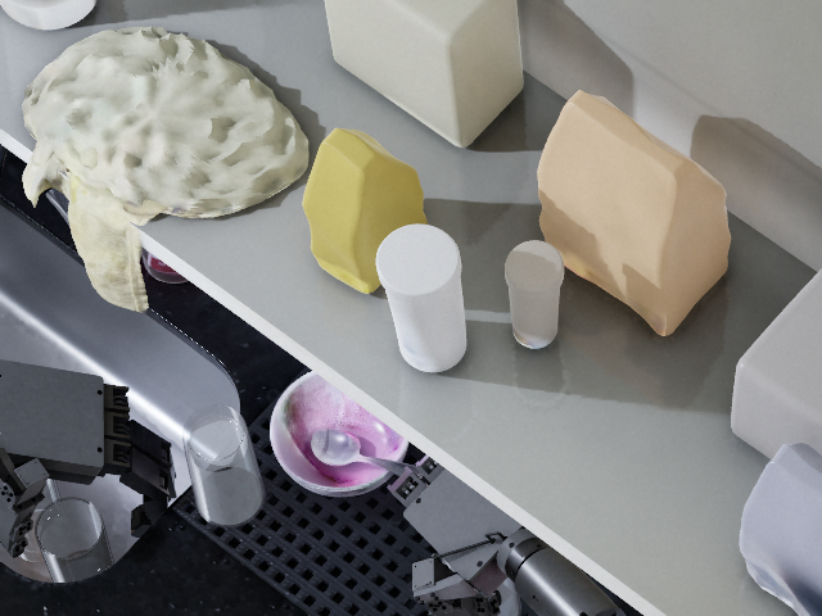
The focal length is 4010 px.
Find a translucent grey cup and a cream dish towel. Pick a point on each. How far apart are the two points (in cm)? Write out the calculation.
Translucent grey cup: at (537, 295), depth ≈ 298.5 cm
Cream dish towel: at (102, 104), depth ≈ 316.0 cm
Gap in the image plane ≈ 37.3 cm
Depth gap = 316.0 − 298.5 = 17.5 cm
Straight-line distance = √(gap in the image plane² + depth gap²) = √(37.3² + 17.5²) = 41.2 cm
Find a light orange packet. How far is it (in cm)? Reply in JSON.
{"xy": [612, 189], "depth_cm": 296.3}
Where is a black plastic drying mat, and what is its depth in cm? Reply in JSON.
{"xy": [389, 555], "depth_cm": 357.7}
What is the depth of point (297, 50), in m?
3.208
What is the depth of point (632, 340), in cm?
307.0
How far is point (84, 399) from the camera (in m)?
3.571
